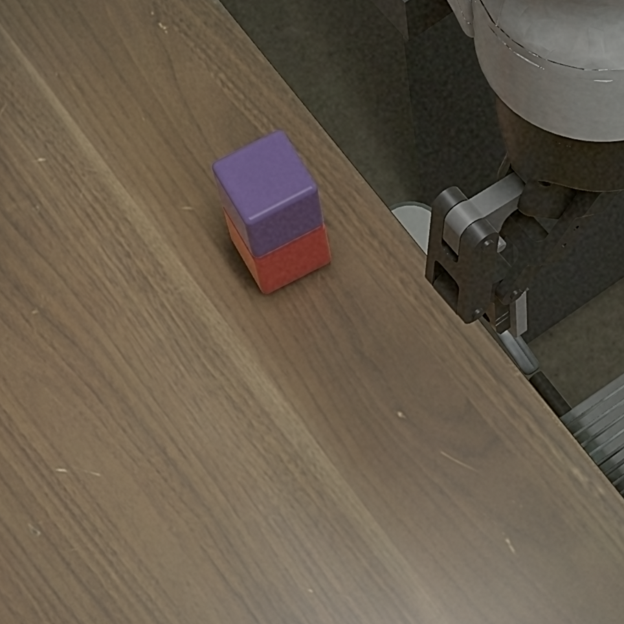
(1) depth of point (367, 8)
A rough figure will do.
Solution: 8 feet
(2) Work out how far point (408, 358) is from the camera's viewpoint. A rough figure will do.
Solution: 4 feet
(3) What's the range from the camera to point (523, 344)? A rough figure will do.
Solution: 6 feet
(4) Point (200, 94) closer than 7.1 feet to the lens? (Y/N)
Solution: Y
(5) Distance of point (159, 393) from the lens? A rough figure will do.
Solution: 4 feet
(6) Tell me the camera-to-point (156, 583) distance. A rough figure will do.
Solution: 4 feet
